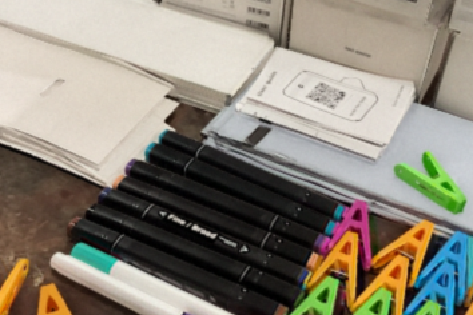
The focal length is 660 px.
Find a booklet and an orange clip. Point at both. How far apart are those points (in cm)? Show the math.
Booklet: at (324, 94), depth ≈ 54.0 cm
Orange clip: at (15, 280), depth ≈ 40.2 cm
Difference in the image plane ≈ 23.6 cm
Depth difference = 54.0 - 40.2 = 13.8 cm
Distance = √(difference in the image plane² + depth difference²) = √(23.6² + 13.8²) = 27.3 cm
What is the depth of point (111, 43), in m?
0.577
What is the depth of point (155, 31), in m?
0.596
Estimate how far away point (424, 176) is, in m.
0.475
